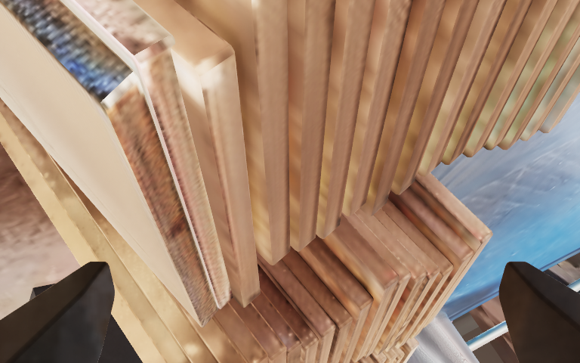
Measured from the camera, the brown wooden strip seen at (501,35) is 12.2cm away.
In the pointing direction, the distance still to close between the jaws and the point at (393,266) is 6.4cm.
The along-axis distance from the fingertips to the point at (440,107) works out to 2.6cm.
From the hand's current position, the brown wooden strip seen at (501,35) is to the right.
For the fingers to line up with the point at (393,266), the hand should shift 3.4cm right.
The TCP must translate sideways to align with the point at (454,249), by 6.1cm right.
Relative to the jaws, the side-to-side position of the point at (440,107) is 3.1cm right.
